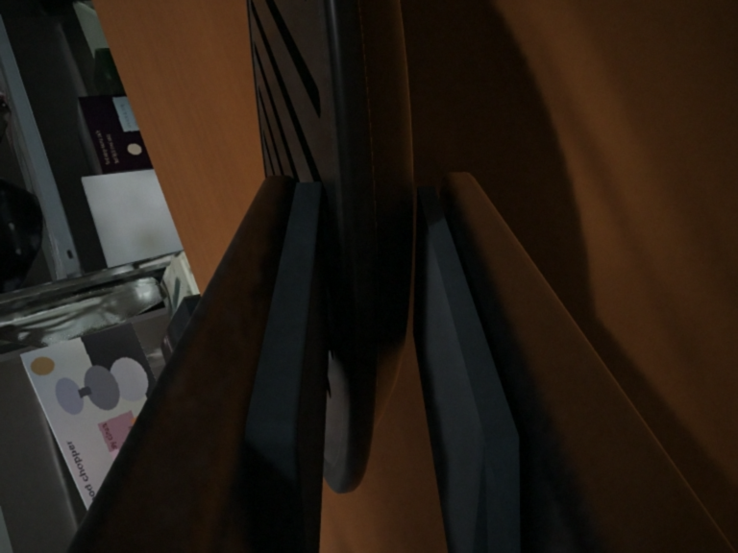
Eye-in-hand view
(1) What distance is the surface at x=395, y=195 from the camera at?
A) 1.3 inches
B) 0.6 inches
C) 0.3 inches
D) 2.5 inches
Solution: D)
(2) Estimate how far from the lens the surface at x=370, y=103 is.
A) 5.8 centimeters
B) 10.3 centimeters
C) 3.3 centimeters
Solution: A)
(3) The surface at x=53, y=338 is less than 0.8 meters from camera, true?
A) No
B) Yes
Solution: A)
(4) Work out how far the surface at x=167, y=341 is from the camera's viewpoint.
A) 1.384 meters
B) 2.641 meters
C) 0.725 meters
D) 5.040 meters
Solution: A)
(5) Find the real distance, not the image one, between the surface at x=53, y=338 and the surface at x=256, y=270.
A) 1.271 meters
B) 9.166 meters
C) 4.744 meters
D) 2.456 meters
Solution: A)
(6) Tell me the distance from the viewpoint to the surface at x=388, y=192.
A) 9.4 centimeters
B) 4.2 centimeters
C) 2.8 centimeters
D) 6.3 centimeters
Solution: D)
